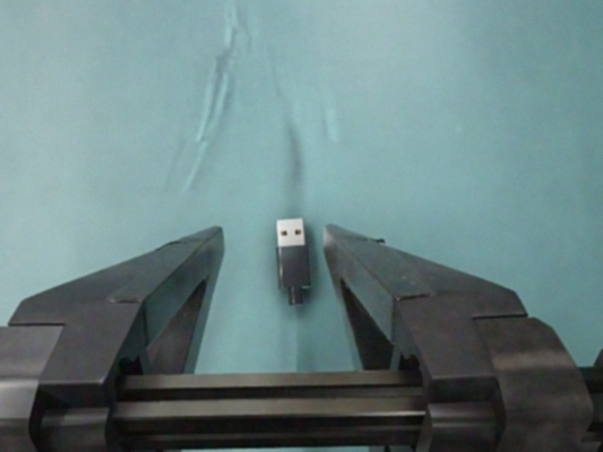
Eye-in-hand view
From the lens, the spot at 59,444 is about 7.7 centimeters away.
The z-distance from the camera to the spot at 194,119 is 22.2 centimeters.
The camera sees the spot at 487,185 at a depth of 21.4 centimeters.
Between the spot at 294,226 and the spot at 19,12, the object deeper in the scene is the spot at 19,12.
